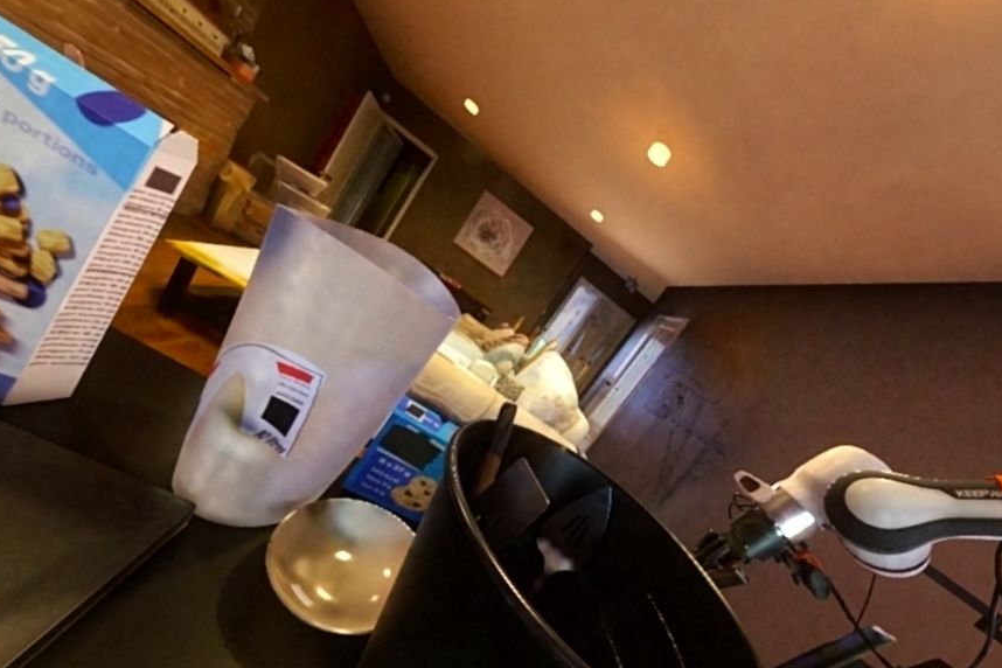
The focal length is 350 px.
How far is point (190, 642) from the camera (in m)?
0.284
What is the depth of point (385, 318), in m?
0.306
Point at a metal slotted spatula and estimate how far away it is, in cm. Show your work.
Pixel: (566, 551)
Edge pixels: (548, 517), (584, 565)
Size in pixels = sqrt((584 - 548)**2 + (565 - 517)**2) = 60 px
Actual size ~ 6.5 cm
Distance from the camera = focal length * actual size / size in pixels = 350 * 6.5 / 60 = 37.9 cm
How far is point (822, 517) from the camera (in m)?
0.532
